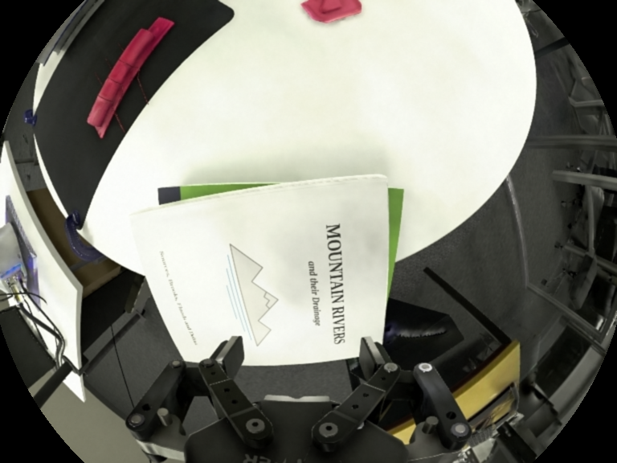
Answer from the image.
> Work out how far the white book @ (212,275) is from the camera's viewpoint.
Around 7.1 in.
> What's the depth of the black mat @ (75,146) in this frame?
8.0 in from the camera.
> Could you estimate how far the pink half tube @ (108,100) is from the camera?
Depth: 7.0 in.
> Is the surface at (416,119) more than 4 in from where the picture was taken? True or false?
True.
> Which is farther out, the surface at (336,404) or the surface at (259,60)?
The surface at (259,60) is the farther one.
